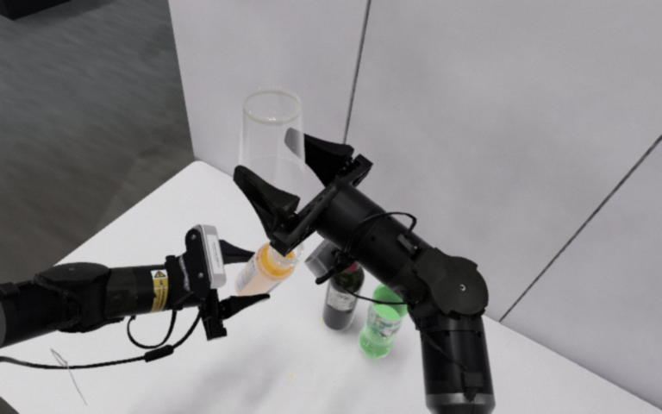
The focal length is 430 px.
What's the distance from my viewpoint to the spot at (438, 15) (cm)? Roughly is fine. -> ~57 centimetres
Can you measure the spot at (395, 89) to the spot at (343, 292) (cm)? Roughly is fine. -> ~34 centimetres
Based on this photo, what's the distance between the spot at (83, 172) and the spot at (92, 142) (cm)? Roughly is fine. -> ~21 centimetres
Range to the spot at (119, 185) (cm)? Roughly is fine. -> ~200 centimetres
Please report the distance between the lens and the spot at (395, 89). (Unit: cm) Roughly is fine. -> ~67 centimetres
